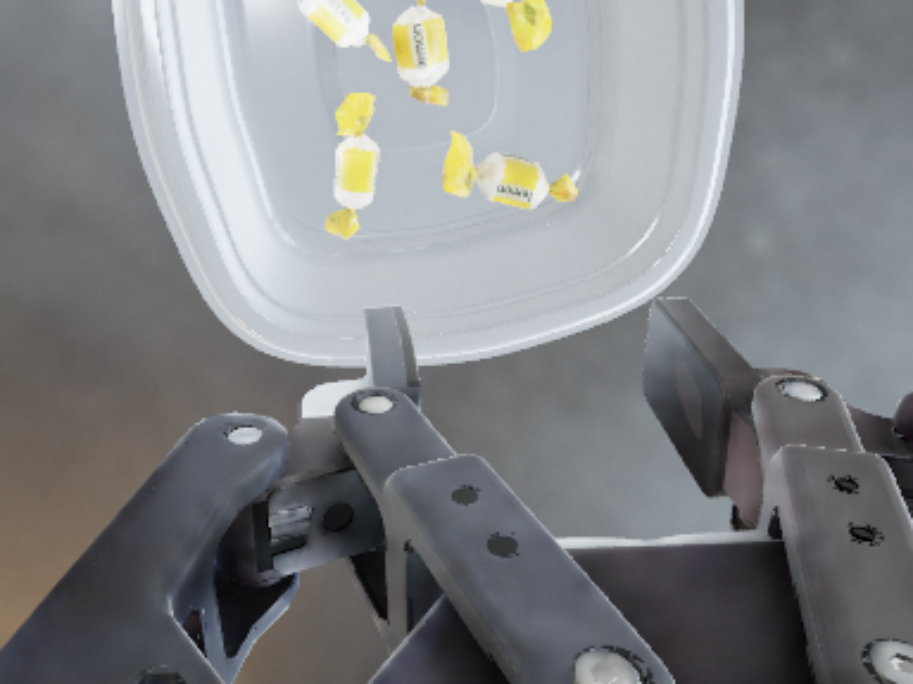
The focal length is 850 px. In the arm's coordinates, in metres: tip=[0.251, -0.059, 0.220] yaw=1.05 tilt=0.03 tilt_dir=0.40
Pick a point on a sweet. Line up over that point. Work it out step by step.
Sweet: pixel (524, 29)
Spot straight below the gripper: (435, 156)
Gap right in the image ≈ 0.027 m
Gap up in the image ≈ 0.043 m
Image right, in the arm's axes = (cos(yaw), sin(yaw)) = (cos(1.05), sin(1.05)) = (0.498, 0.867)
Image up, in the arm's axes = (-sin(yaw), cos(yaw)) = (-0.867, 0.498)
Move = gap right × image right + gap up × image up = 0.027 × (0.498, 0.867) + 0.043 × (-0.867, 0.498) = (-0.024, 0.045) m
Goal = tip + move = (0.251, -0.059) + (-0.024, 0.045) = (0.227, -0.014) m
Distance to move = √((-0.024)² + 0.045²) = 0.051 m
Lined up before moving (within 0.02 m)? 0.051 ≥ 0.02, so no
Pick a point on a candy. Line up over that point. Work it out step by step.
Candy: pixel (345, 27)
Spot straight below the gripper: (435, 156)
Gap right in the image ≈ -0.031 m
Gap up in the image ≈ 0.046 m
Image right, in the arm's axes = (cos(yaw), sin(yaw)) = (cos(1.05), sin(1.05)) = (0.498, 0.867)
Image up, in the arm's axes = (-sin(yaw), cos(yaw)) = (-0.867, 0.498)
Move = gap right × image right + gap up × image up = -0.031 × (0.498, 0.867) + 0.046 × (-0.867, 0.498) = (-0.055, -0.004) m
Goal = tip + move = (0.251, -0.059) + (-0.055, -0.004) = (0.196, -0.063) m
Distance to move = √((-0.055)² + (-0.004)²) = 0.055 m
Lined up before moving (within 0.02 m)? 0.055 ≥ 0.02, so no
